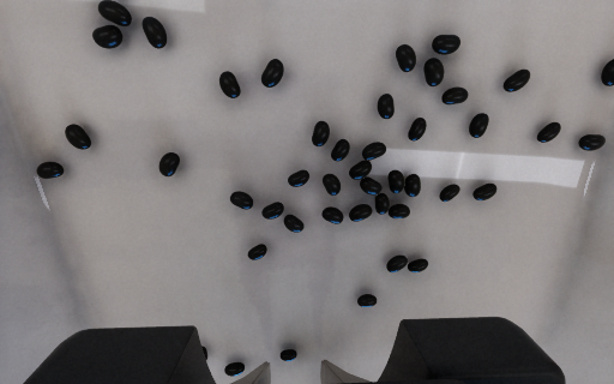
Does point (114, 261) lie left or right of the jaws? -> left
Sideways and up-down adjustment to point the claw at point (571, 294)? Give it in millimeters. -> 139 mm to the right, then 32 mm up
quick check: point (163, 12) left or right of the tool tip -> left
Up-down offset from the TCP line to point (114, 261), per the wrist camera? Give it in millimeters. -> 60 mm up
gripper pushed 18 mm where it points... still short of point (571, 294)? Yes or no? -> no
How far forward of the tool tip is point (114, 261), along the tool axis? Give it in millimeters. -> 6 mm
